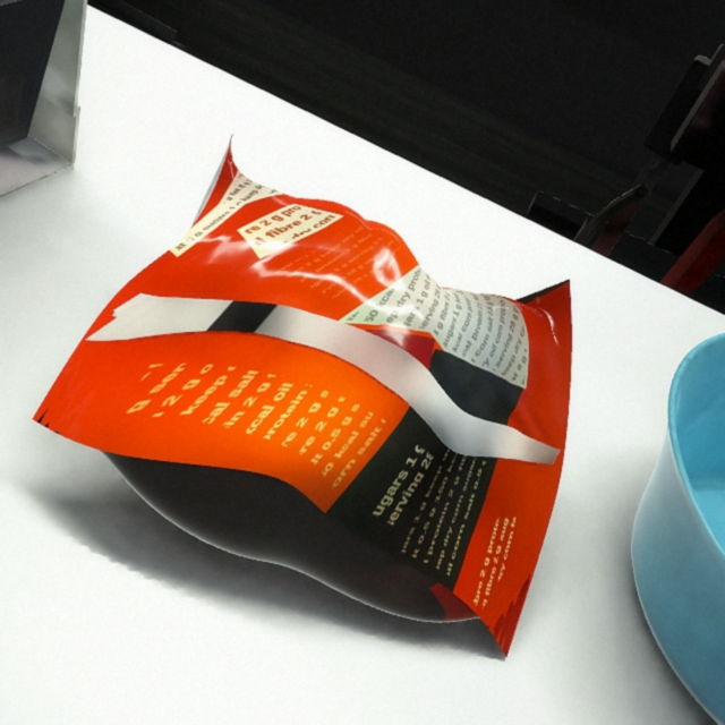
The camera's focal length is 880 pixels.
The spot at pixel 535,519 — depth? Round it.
Depth: 29 cm.

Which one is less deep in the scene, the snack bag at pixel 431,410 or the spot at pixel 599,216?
The snack bag at pixel 431,410 is closest.

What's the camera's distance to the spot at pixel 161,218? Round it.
I'd say 37 cm.

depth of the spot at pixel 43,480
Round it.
27 cm.

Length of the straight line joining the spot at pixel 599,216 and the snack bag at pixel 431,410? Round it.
It comes to 49 cm.

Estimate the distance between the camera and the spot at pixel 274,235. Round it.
Around 27 cm.

